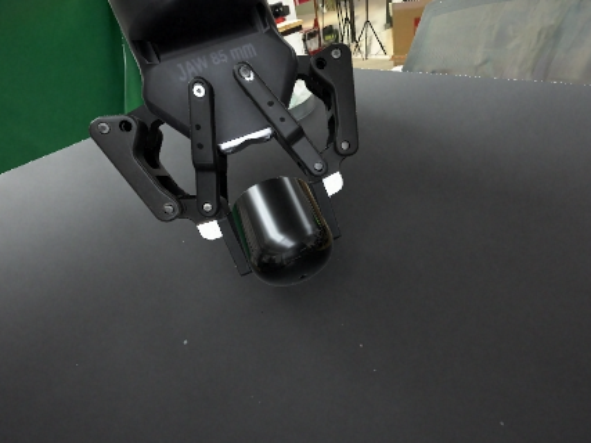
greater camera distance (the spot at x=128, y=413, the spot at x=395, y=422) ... The spot at x=128, y=413
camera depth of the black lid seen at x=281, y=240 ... 0.13 m
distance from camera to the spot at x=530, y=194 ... 0.18 m
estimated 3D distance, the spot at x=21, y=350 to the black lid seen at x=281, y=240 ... 0.22 m
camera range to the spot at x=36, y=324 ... 0.21 m
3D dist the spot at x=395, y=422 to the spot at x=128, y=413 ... 0.14 m
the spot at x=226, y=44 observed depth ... 0.13 m
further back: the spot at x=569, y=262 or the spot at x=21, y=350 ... The spot at x=21, y=350
